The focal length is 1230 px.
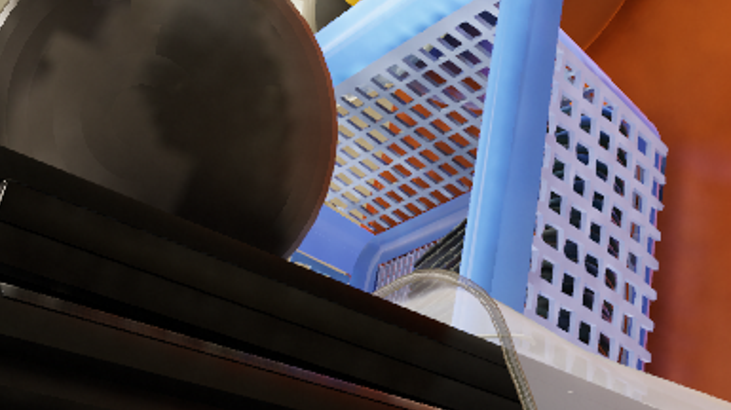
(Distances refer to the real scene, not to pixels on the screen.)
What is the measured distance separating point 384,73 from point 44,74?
370 millimetres

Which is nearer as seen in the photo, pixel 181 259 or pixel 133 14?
pixel 181 259

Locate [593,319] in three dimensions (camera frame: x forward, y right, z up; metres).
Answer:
(0.462, 0.086, -0.044)

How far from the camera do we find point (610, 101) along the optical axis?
1.642 ft

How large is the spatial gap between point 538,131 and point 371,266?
1.050 feet

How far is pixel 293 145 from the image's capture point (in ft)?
0.806

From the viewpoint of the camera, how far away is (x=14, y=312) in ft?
0.500

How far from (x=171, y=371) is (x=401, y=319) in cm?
6.2

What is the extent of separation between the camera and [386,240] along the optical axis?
2.391 feet

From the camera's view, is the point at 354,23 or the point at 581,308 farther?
the point at 354,23

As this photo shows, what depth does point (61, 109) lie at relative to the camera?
236 millimetres

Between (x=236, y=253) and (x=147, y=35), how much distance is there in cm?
5.9

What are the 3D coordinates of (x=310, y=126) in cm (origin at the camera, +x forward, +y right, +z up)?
(24.8, -1.1, 1.6)

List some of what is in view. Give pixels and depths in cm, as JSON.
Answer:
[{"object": "blue basket", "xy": [519, 78], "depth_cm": 43.4}]

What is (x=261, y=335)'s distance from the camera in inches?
7.64

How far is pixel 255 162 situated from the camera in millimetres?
242

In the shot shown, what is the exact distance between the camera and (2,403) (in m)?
0.149

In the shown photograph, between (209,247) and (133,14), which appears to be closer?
(209,247)
